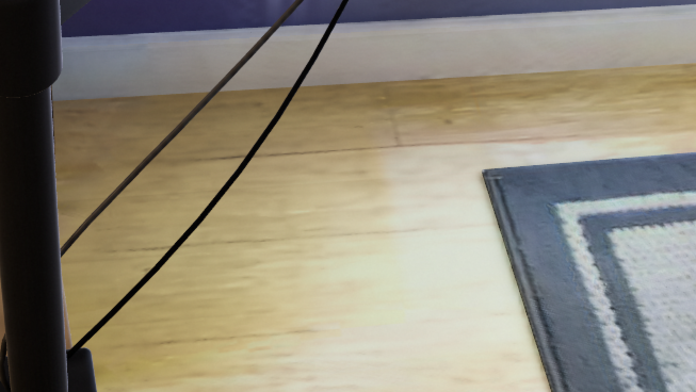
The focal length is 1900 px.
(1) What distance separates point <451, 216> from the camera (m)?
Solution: 2.22 m
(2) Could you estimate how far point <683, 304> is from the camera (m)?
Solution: 2.15 m
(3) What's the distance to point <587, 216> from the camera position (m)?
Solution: 2.23 m
